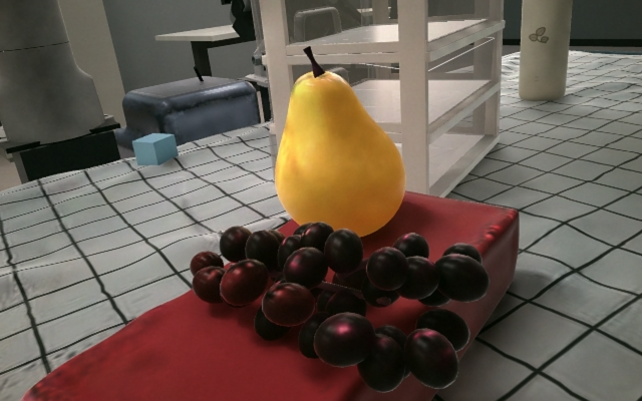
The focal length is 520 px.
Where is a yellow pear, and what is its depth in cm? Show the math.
Pixel: (322, 154)
Opposite edges: (284, 131), (401, 156)
Apparent size = √((401 − 284)² + (156 − 131)²) = 120 px
Physical size ≈ 6.6 cm
Depth = focal length × physical size ÷ apparent size = 520 × 6.6 ÷ 120 = 28.6 cm
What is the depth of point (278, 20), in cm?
42.8
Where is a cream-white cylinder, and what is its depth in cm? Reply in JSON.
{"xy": [543, 69], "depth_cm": 71.0}
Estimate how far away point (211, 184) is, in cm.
53.9
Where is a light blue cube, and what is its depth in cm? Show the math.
Pixel: (157, 152)
Opposite edges: (135, 154), (176, 144)
Apparent size = √((176 − 135)² + (154 − 144)²) = 42 px
Physical size ≈ 4.9 cm
Depth = focal length × physical size ÷ apparent size = 520 × 4.9 ÷ 42 = 60.7 cm
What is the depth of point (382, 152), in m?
0.276
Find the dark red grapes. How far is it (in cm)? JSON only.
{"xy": [369, 349], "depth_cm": 16.7}
